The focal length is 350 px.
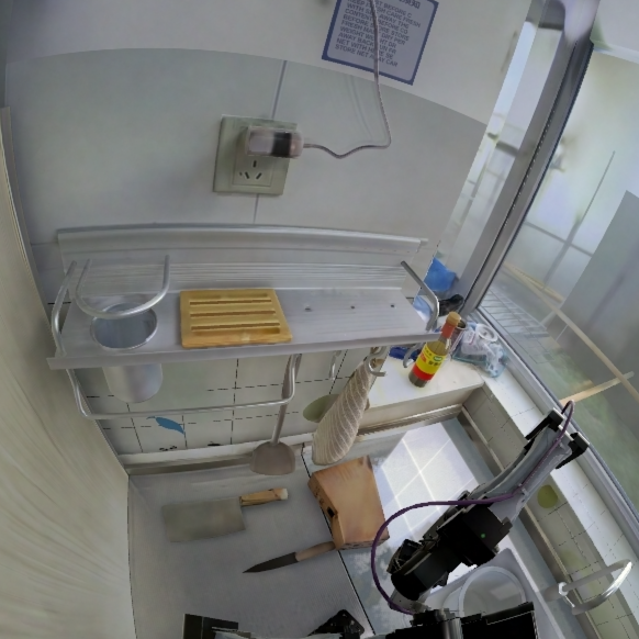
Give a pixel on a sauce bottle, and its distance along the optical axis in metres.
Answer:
[421, 380], 0.852 metres

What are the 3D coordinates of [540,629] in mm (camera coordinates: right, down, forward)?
(582, 827, 519)

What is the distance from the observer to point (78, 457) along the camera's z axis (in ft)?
1.373

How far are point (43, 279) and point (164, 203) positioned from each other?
0.636 feet

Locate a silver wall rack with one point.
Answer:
(342,278)

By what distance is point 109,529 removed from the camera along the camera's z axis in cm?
46.9

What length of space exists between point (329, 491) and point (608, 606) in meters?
0.845

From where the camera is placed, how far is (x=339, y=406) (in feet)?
2.089

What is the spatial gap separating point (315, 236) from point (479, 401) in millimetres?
812

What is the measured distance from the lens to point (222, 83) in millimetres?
290

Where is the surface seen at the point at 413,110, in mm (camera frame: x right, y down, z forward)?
(115, -263, 369)

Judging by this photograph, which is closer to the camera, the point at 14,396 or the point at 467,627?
the point at 467,627

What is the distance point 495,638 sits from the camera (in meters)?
0.199

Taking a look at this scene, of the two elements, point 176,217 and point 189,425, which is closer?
point 176,217

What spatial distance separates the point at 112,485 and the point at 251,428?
0.323 metres

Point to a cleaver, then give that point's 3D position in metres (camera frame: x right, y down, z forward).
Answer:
[213, 524], at (-0.233, 0.439, 0.635)

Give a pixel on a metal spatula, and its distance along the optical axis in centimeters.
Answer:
(265,460), 67.8 centimeters

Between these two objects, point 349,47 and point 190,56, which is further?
point 349,47

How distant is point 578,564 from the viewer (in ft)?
1.866

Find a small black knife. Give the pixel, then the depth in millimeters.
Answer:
(295, 558), 613 millimeters

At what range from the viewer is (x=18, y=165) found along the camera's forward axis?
25.1 cm

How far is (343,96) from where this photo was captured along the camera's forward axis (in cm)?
33.7

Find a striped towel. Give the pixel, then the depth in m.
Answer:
[333,436], 0.660 m
